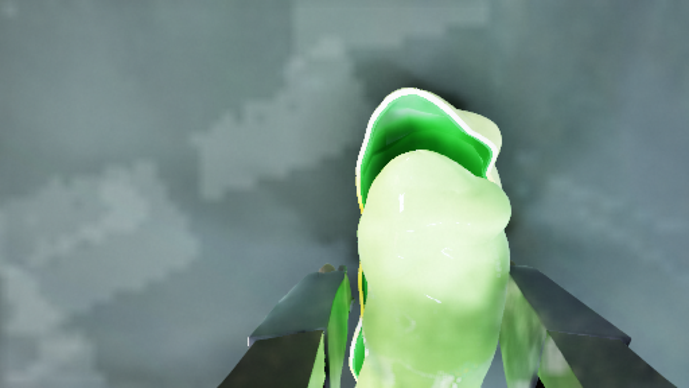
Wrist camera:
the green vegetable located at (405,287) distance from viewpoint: 13.0 centimeters
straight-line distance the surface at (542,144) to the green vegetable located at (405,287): 4.4 centimeters
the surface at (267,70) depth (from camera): 14.5 centimeters
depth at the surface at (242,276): 17.8 centimeters
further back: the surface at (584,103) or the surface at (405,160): the surface at (584,103)
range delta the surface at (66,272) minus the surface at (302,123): 2.5 centimeters
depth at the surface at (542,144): 15.5 centimeters
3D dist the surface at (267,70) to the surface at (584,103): 5.8 centimeters
